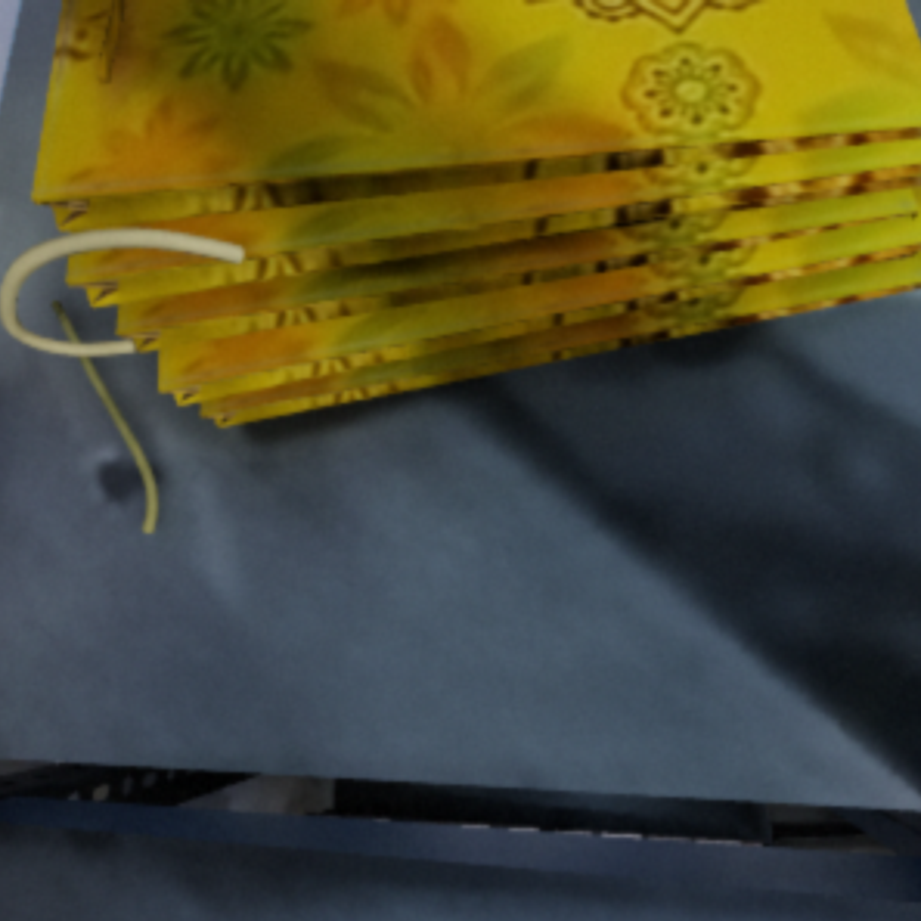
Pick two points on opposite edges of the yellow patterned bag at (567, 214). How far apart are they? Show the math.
Real span ≈ 20.1 cm
Edge pixels: (68, 270), (914, 176)
Span in the image = √((914 - 68)² + (270 - 176)²) = 851 px
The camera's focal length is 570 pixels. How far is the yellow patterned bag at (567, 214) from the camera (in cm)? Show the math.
Depth = focal length × real span / span in the image = 570 × 20.1 / 851 = 13.5 cm
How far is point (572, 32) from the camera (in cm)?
13.8
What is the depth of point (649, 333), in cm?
15.3
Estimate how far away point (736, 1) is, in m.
0.137
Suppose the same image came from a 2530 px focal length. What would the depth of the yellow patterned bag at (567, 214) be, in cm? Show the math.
Depth = focal length × real span / span in the image = 2530 × 20.1 / 851 = 59.8 cm
